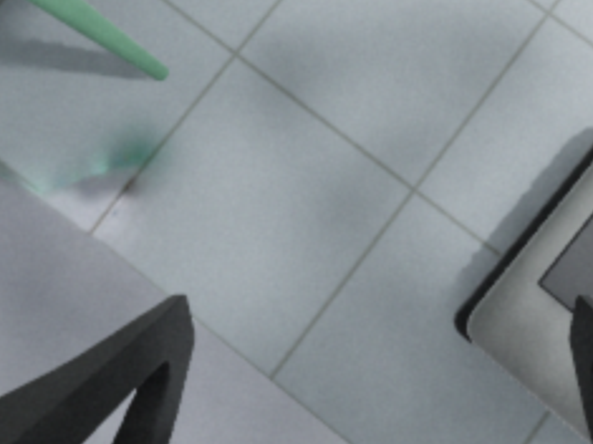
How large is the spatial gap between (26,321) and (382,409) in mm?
619

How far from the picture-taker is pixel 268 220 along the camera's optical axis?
1.12 metres

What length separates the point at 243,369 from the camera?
1.08m

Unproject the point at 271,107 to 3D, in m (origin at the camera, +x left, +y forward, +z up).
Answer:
(0.042, 1.119, 0.232)

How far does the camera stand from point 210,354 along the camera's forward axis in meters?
1.05

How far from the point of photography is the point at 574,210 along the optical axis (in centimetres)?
83.3

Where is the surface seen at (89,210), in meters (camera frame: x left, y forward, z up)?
(0.388, 1.183, 0.031)

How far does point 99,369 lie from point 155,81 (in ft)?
3.70

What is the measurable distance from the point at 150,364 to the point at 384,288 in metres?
0.99

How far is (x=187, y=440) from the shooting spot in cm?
78.1

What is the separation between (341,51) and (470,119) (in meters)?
0.29

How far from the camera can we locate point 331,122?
1.10 m

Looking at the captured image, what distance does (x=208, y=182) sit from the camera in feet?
3.75

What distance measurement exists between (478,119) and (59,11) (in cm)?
72.3

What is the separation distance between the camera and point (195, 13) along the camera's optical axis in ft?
3.76

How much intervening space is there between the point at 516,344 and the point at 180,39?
85.5 cm

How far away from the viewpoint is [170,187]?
115.5cm

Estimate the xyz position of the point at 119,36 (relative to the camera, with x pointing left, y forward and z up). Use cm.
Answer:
(27.8, 94.7, 30.7)
